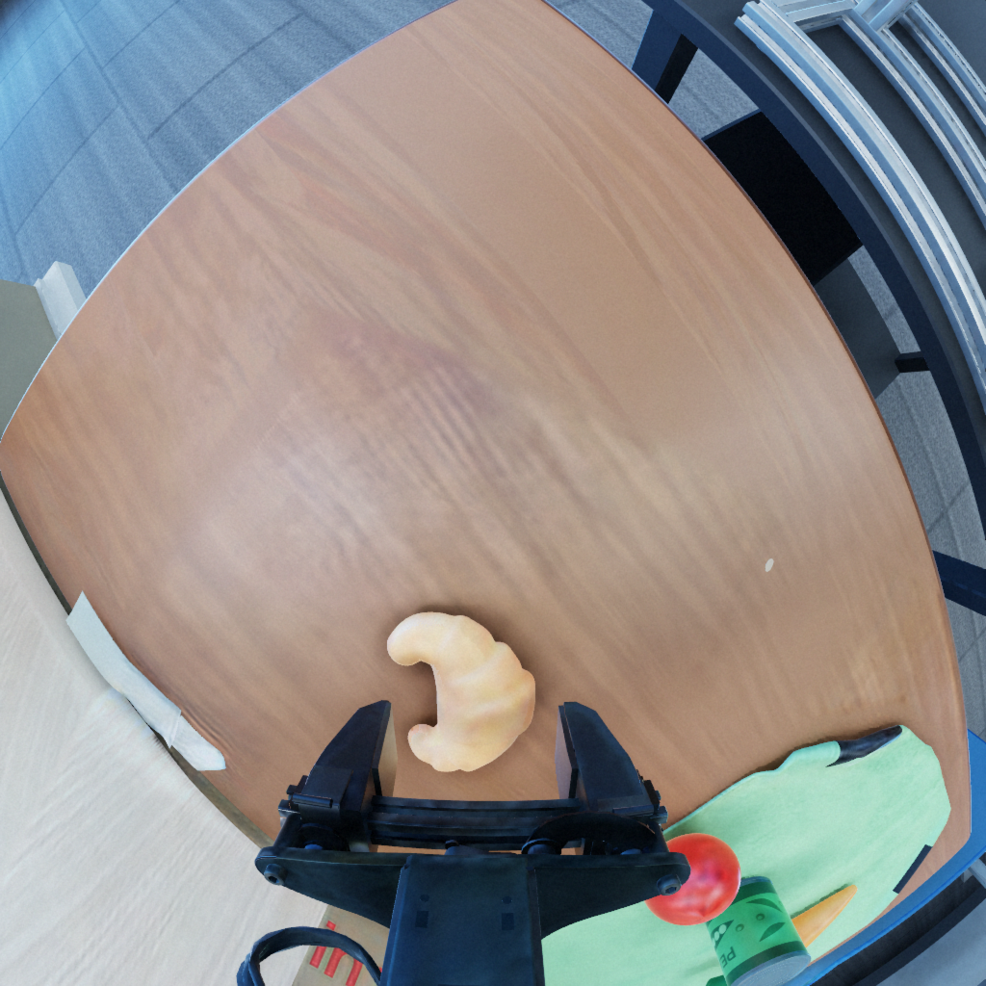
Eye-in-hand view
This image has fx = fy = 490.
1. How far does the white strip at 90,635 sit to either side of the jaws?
18.4 centimeters to the left
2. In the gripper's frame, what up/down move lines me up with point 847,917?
24.7 centimeters down
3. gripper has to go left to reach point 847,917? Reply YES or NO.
NO
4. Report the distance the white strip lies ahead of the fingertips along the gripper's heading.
2.5 centimeters
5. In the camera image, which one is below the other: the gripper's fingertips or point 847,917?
point 847,917
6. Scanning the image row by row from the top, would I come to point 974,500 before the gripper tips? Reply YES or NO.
YES
